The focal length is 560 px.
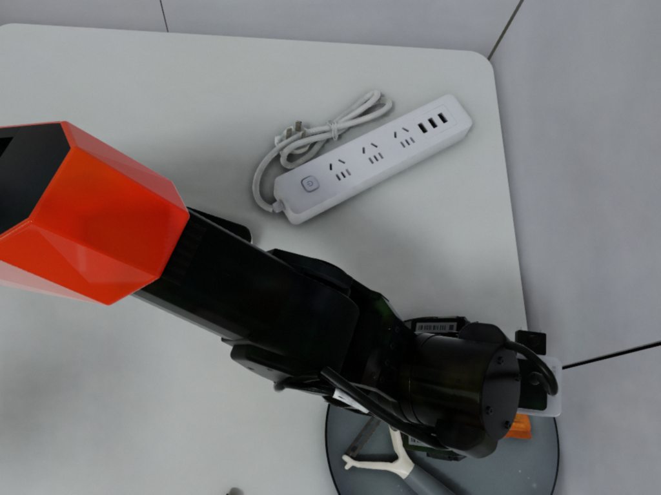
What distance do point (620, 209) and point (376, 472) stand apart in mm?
315

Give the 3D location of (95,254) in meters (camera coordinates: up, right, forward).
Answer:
(-0.003, -0.110, 0.262)

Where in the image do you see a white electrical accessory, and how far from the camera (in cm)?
(286, 145), 61.0 cm

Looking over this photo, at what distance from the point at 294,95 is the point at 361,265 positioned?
22.1 cm

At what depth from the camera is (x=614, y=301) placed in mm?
454

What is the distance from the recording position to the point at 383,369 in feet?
1.090

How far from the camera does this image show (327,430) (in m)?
0.515

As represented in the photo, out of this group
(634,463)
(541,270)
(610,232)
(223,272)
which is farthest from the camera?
(541,270)

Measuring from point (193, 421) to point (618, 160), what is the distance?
0.436 metres

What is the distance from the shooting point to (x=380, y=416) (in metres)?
0.303

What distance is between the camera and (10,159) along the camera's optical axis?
290 millimetres

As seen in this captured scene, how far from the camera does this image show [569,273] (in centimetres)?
52.2

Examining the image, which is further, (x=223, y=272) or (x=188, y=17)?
(x=188, y=17)

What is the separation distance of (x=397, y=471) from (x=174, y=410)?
0.705 ft

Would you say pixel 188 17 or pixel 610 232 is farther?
pixel 188 17

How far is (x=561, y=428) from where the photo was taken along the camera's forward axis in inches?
20.92

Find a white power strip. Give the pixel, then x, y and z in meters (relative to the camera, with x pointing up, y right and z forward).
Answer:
[435, 128], at (0.133, 0.117, 0.627)

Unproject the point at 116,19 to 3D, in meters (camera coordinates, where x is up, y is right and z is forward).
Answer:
(0.265, -0.248, 0.649)

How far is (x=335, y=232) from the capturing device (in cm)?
60.7
